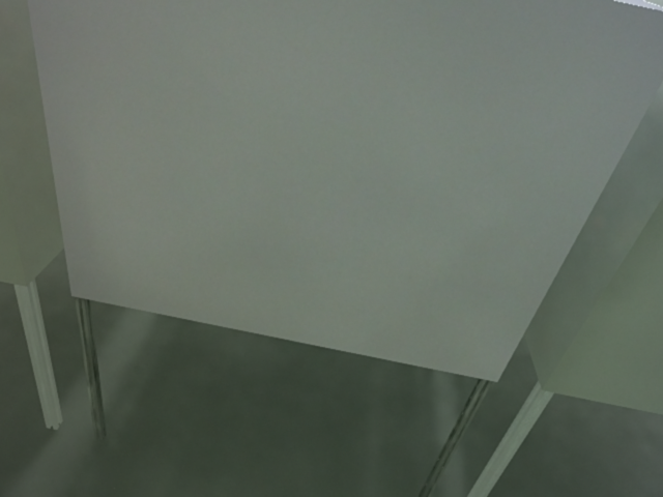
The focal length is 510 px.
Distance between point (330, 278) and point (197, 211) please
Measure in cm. roughly 38 centimeters
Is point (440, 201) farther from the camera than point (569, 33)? yes
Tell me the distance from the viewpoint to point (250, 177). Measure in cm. roughly 118 centimeters
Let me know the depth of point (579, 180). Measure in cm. roughly 110 centimeters
